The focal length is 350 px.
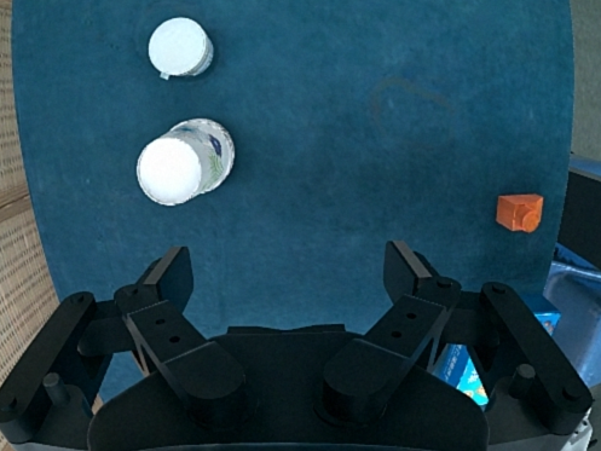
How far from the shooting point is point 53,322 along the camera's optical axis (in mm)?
81

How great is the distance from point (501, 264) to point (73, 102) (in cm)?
55.4

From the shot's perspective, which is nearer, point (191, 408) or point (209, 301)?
point (191, 408)

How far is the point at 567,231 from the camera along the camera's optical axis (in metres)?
0.516

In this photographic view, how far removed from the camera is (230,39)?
30.3 centimetres

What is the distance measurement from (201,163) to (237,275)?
17.3 cm

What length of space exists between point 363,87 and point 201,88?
0.162 m

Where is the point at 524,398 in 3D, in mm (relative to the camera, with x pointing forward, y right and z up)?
(63, 54, -40)

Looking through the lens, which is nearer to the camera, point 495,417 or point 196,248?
point 495,417

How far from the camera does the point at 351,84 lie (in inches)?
12.71

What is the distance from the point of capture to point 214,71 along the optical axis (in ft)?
1.026

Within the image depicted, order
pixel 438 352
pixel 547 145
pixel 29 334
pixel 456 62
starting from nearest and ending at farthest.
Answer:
pixel 438 352 → pixel 456 62 → pixel 547 145 → pixel 29 334

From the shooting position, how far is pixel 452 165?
0.353 metres

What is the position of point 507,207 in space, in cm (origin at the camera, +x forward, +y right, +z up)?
(34.9, 23.8, 2.3)

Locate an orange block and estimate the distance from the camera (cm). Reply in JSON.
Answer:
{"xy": [518, 212], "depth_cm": 33.3}

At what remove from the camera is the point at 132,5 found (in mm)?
282

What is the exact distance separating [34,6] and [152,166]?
297 millimetres

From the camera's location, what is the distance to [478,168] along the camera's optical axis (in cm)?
35.5
